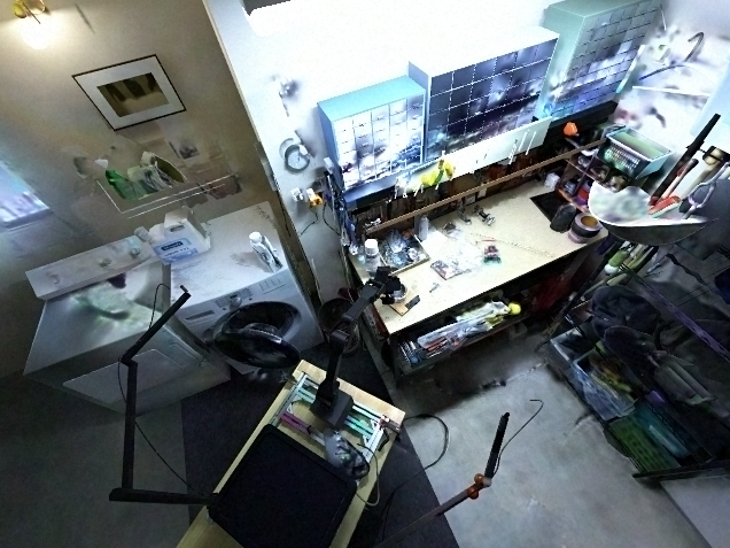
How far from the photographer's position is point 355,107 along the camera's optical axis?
1.20 m

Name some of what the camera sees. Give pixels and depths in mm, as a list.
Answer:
- washing machine door [258, 345]: 1886 mm
- open tool drawer [427, 327]: 1858 mm
- black rounded square slab [278, 512]: 1214 mm
- large white jug [180, 231]: 1853 mm

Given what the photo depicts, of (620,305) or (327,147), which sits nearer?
(327,147)

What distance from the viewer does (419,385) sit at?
236.2 cm

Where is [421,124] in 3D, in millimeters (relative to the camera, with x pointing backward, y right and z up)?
(-1330, 232, 610)

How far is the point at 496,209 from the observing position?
6.723 feet

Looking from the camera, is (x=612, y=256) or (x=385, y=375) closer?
(x=612, y=256)

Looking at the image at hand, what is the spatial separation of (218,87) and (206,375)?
6.209 ft

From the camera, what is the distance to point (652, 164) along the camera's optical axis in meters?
1.57

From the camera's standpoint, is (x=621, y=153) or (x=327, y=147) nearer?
(x=327, y=147)

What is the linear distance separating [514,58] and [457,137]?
343 mm

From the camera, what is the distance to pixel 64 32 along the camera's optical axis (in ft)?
4.85

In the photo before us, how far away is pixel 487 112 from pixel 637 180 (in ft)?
3.06

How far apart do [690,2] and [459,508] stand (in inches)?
104.87

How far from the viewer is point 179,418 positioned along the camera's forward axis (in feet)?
7.84

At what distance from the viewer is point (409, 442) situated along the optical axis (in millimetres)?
2142

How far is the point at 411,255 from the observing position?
1854 mm

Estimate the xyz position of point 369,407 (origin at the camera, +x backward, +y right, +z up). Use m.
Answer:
(-1.587, 0.019, -0.652)
